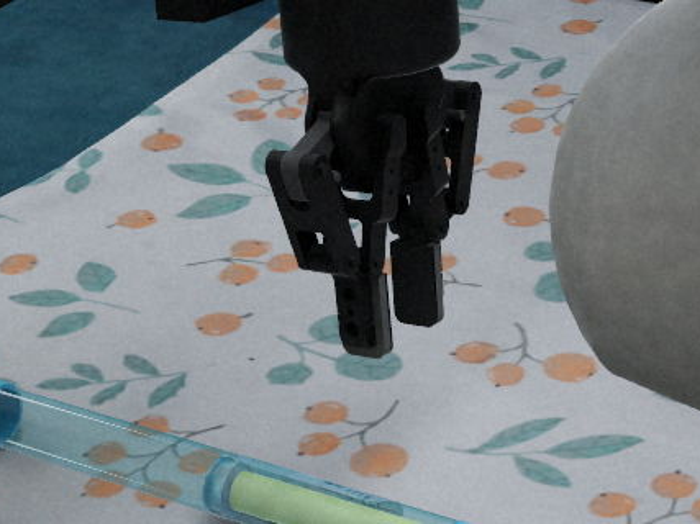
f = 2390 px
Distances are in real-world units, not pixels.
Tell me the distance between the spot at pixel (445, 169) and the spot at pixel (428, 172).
~1.1 cm
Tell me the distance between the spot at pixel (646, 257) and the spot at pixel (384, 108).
~47.3 cm
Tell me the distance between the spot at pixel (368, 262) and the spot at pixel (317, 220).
~3.8 cm
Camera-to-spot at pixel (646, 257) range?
~53.3 cm
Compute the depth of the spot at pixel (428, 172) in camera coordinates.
~102.6 cm
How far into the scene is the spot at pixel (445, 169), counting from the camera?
~103.3 cm
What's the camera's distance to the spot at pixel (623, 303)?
~54.3 cm
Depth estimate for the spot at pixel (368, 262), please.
~100.1 cm
